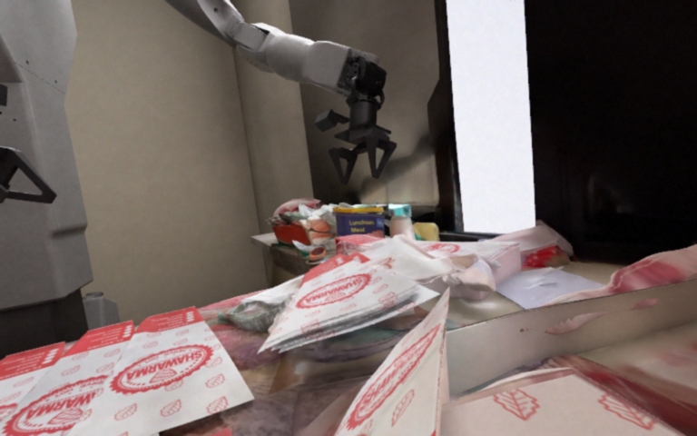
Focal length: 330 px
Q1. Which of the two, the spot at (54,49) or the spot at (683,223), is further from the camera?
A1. From the camera's viewpoint, the farther of the spot at (54,49) and the spot at (683,223) is the spot at (54,49).

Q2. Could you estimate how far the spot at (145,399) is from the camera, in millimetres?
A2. Along the camera's viewing axis, the spot at (145,399) is 241 mm out.

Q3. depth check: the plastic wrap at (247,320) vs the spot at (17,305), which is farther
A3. Of the plastic wrap at (247,320) and the spot at (17,305), the one farther from the camera is the spot at (17,305).

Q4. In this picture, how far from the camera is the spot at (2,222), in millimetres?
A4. The distance from the camera to the spot at (2,222) is 583 mm.

